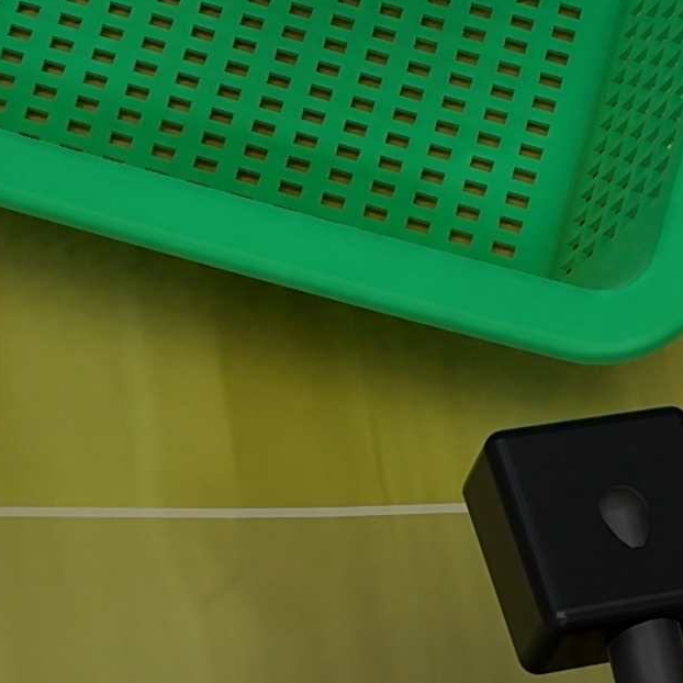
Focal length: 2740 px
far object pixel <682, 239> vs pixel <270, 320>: pixel <270, 320>
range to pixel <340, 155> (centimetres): 75.6
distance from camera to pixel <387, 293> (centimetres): 62.5
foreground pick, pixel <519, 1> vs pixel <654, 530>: pixel <654, 530>
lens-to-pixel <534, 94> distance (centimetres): 75.7
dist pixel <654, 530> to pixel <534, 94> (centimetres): 28.0
